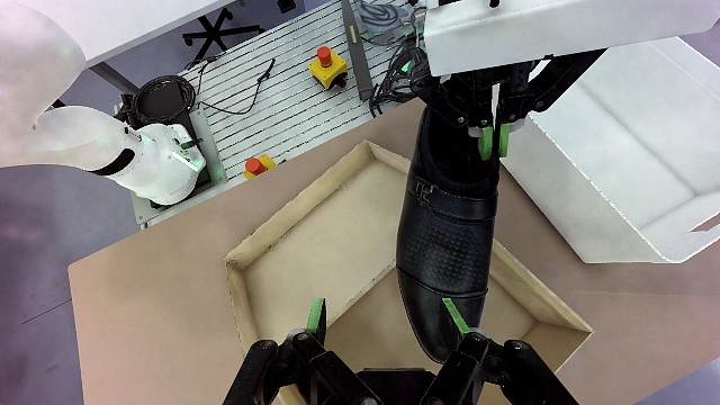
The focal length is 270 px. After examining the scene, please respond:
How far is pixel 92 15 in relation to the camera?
0.827 meters

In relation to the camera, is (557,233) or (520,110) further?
(557,233)

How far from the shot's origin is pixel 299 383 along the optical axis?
144 mm

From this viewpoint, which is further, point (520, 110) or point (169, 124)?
point (169, 124)

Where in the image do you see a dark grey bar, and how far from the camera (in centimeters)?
(365, 78), 67.8 centimeters

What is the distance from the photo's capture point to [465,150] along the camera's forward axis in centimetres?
29.7

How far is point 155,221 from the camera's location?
687 millimetres

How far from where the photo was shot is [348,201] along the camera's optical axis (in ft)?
1.549

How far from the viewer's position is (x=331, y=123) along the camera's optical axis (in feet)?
2.307

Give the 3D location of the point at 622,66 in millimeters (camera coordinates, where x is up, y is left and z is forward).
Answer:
(222, -429, 438)

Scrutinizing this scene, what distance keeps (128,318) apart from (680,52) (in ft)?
3.197

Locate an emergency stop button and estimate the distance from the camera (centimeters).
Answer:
(324, 66), 68.6 centimeters

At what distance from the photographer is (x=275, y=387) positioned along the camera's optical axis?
13.8 cm

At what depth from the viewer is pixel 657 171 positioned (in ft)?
1.480

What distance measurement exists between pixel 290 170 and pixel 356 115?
0.262 meters

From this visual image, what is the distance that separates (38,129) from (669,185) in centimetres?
100.7

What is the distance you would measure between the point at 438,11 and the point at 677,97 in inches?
21.23

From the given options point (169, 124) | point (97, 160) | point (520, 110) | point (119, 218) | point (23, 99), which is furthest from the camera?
point (119, 218)

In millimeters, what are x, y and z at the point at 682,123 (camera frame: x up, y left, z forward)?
(120, -487, 406)
